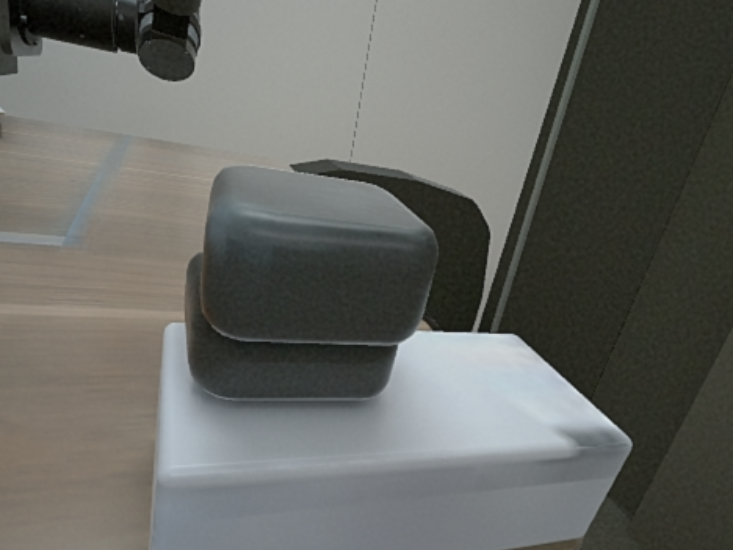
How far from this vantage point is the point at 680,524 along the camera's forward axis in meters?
1.270

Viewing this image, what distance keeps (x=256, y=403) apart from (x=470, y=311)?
192.5 cm

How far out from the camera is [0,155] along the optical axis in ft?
1.645

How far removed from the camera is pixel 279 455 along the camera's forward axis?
121 mm

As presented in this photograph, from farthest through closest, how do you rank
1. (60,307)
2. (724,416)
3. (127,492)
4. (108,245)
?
(724,416), (108,245), (60,307), (127,492)

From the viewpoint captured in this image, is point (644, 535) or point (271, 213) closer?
point (271, 213)

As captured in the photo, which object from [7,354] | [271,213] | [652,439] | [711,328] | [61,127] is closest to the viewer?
[271,213]

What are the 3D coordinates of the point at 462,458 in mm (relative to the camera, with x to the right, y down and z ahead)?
(26, 50, 136)

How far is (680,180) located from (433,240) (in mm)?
1555

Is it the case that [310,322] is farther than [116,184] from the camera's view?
No

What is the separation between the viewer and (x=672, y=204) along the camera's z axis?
1.421 metres

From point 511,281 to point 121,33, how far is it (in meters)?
1.526

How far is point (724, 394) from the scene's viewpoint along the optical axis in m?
1.202

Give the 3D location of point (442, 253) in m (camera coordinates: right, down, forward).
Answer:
(0.276, -0.075, 1.864)

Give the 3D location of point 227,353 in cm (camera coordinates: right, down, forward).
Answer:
(-3.4, 1.9, 12.5)

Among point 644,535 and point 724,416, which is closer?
point 724,416

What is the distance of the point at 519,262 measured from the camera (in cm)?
201.6

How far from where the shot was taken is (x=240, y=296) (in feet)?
0.354

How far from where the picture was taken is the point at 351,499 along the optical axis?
129 mm

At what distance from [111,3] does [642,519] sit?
171.9 centimetres

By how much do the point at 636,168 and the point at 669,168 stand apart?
11.2 cm

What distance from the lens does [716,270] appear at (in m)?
1.297

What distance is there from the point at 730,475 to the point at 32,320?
4.747 feet
